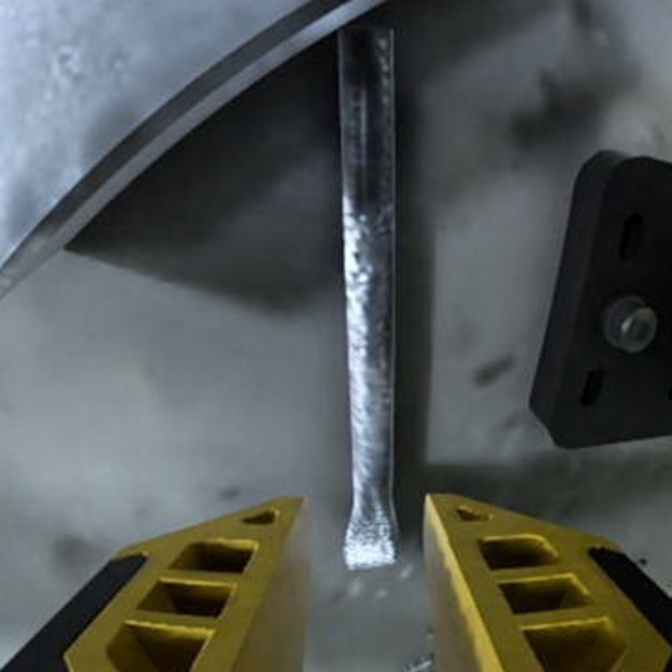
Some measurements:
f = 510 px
Q: Please tell me the depth of the grey steel chisel at (x=371, y=274) as seen from the camera.
A: 17.0 centimetres
B: 4.8 centimetres
C: 9.0 centimetres
A: C
Q: What's the distance to the point at (x=333, y=10) from the camera position?
A: 5.1 centimetres
B: 1.2 centimetres
C: 0.6 centimetres
D: 2.5 centimetres
A: A
Q: Which one is farther, camera-wise: the point at (x=392, y=559) or the point at (x=459, y=592)?
A: the point at (x=392, y=559)
B: the point at (x=459, y=592)
A: A
Q: Guess how far the point at (x=441, y=656) is from the lens.
A: 7.2 centimetres
B: 5.1 centimetres
A: A
Q: Can you tell how far the point at (x=362, y=85) is from the camera?
A: 7.7 centimetres
B: 13.2 centimetres
A: A
Q: From this vantage point, how far off is the point at (x=349, y=182)?
A: 1.9 centimetres
B: 3.1 centimetres
C: 5.1 centimetres
D: 8.5 centimetres
A: D
Q: How far does the point at (x=553, y=380) lie from the point of view of this shot?
A: 20.0 centimetres
B: 10.4 centimetres
A: B
